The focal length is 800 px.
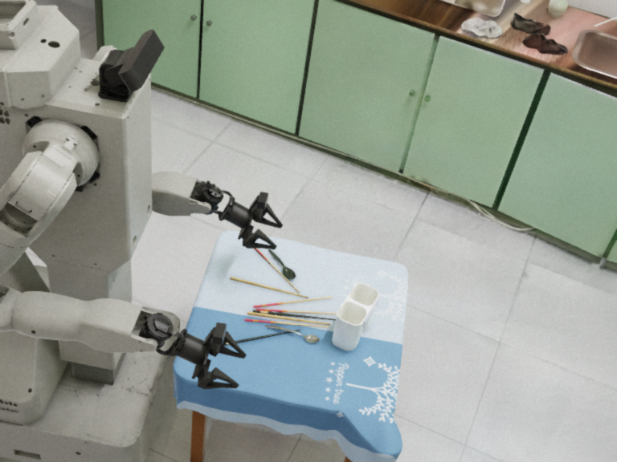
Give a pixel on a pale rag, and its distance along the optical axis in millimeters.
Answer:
(496, 30), 3024 millimeters

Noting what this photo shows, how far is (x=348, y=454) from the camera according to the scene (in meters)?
2.121

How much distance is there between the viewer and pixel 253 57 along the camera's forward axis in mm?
3485

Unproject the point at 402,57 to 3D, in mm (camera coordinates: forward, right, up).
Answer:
(3188, 374, 689)

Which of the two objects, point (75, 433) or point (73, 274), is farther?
point (75, 433)

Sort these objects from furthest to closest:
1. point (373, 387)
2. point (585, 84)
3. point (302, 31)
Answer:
point (302, 31)
point (585, 84)
point (373, 387)

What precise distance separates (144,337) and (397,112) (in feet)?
6.096

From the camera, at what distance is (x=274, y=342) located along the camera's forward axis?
2.179 m

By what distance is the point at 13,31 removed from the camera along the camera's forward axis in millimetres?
1574

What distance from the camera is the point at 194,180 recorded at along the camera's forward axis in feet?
7.183

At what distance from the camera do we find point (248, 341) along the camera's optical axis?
2170 mm

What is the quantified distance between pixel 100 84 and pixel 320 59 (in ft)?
5.941

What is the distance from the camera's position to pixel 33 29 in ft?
5.412

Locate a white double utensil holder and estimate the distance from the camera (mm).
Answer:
(364, 297), 2237 mm

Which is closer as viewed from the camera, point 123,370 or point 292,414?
point 292,414

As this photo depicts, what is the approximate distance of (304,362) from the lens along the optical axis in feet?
7.020

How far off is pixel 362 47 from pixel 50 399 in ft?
5.974

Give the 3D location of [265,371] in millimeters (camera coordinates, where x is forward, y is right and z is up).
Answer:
(2103, -112, -369)

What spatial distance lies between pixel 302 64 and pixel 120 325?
1.899 meters
